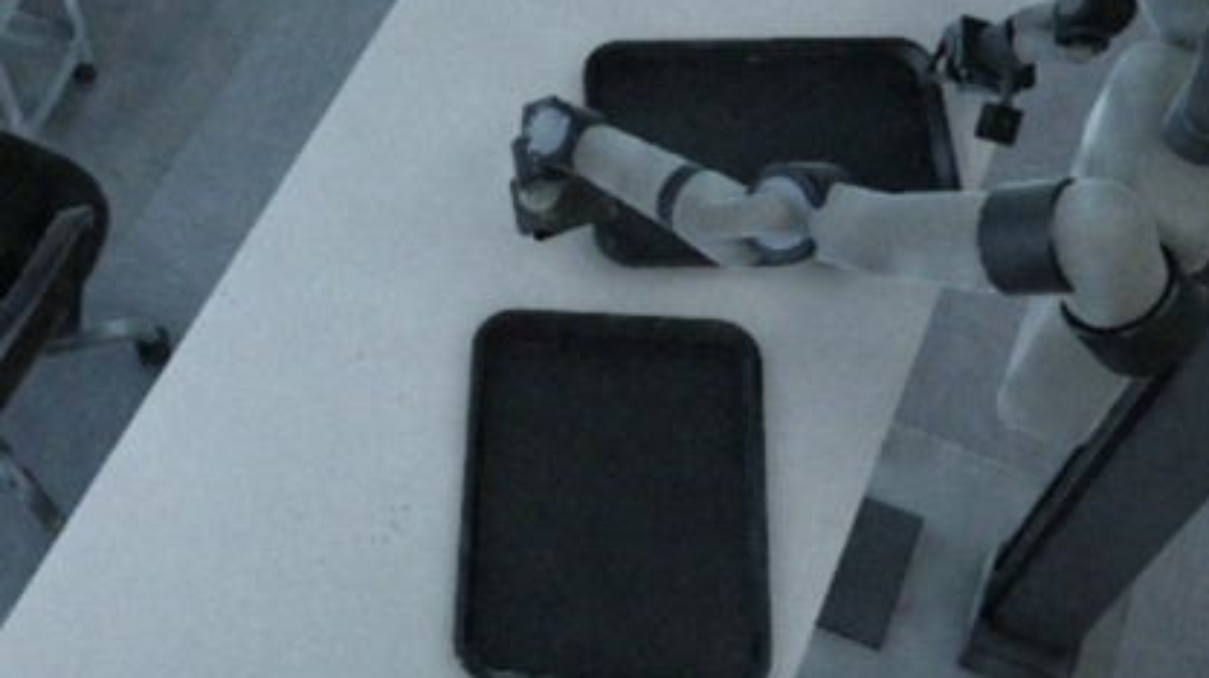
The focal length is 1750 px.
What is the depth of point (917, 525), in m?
2.34
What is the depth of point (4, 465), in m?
2.46
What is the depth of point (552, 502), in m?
1.78
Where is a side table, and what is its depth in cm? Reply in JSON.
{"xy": [33, 68], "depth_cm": 290.3}
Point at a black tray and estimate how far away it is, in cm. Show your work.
Pixel: (653, 537)
Endpoints: (461, 496), (767, 512)
Span in pixels = sqrt((767 - 461)^2 + (512 - 496)^2) = 306 px
True span ≈ 30.9 cm
Distance = focal length * true span / span in pixels = 1750 * 30.9 / 306 = 176.7 cm
